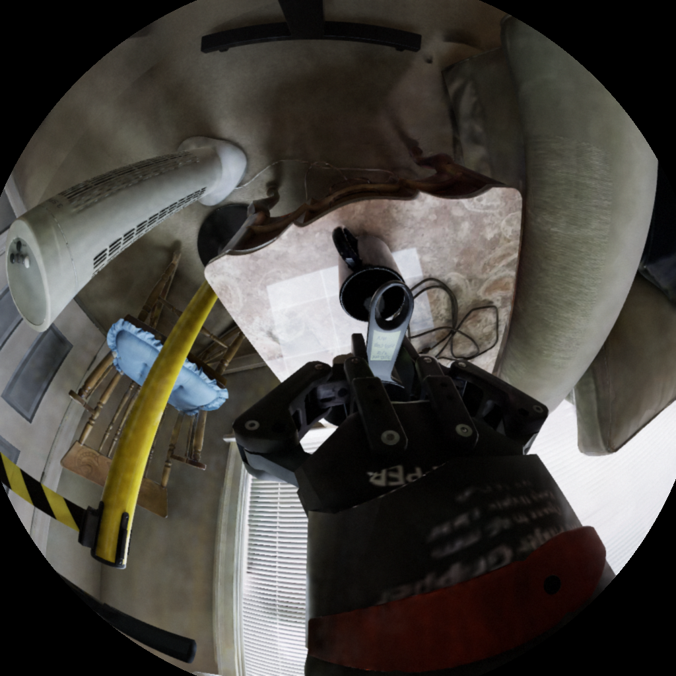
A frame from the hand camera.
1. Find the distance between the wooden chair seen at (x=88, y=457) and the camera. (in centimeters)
Roughly 57.2 cm.
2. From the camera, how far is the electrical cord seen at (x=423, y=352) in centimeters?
Roughly 50.4 cm.
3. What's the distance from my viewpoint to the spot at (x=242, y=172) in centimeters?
Roughly 67.1 cm.
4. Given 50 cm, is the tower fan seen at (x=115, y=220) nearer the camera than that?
Yes.
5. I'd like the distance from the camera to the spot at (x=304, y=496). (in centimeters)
Roughly 6.3 cm.
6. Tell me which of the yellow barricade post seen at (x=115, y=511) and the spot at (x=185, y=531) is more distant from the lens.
The spot at (x=185, y=531).
